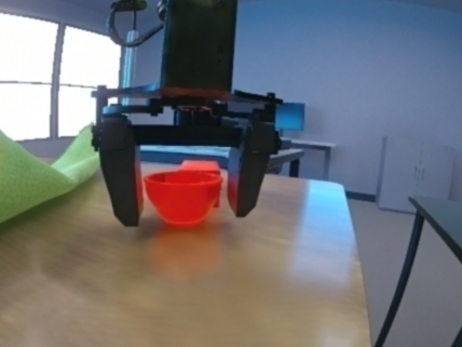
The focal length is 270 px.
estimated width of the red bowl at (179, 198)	38 mm
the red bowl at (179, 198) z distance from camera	137 mm
